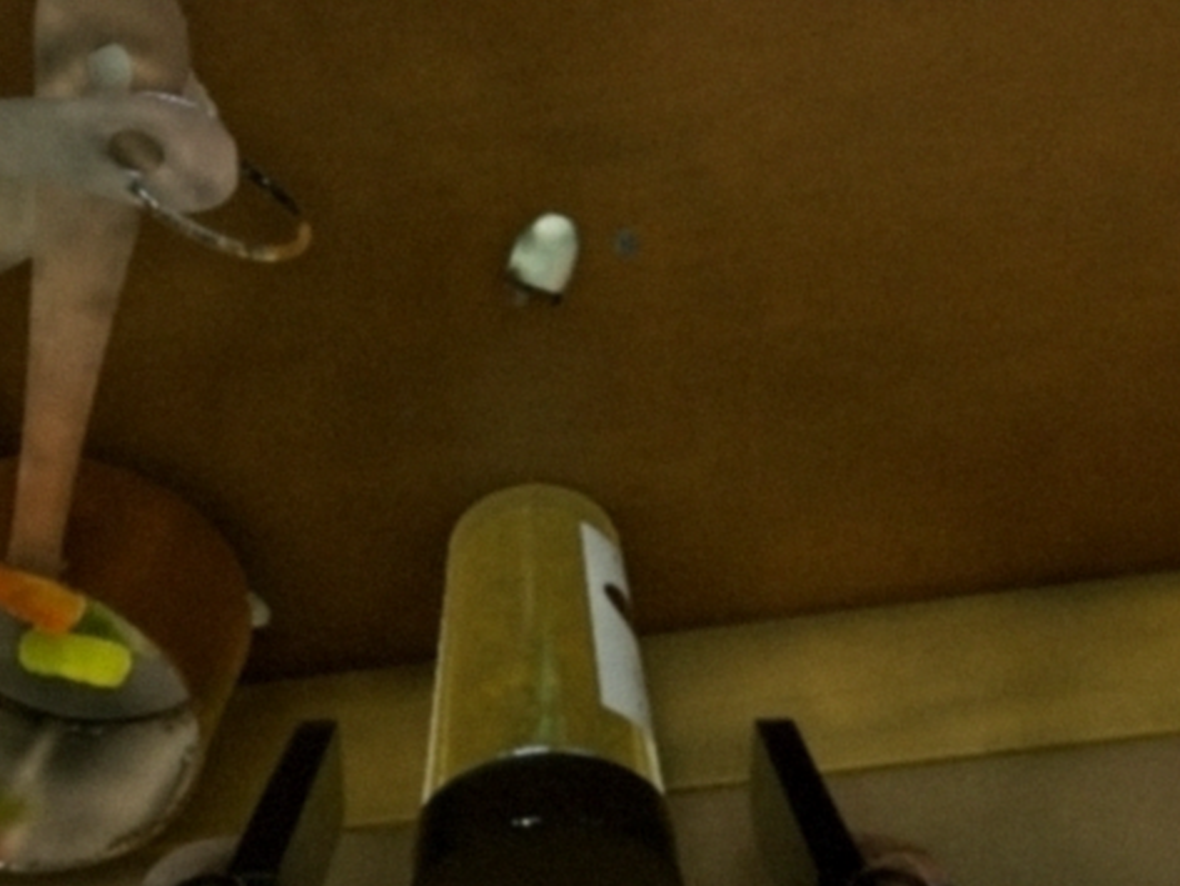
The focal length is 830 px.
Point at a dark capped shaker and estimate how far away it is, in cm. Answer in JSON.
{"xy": [577, 677], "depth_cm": 14.5}
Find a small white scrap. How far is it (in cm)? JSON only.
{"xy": [547, 253], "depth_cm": 16.3}
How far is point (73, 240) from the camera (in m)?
0.122
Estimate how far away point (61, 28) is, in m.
0.109
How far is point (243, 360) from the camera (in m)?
0.177
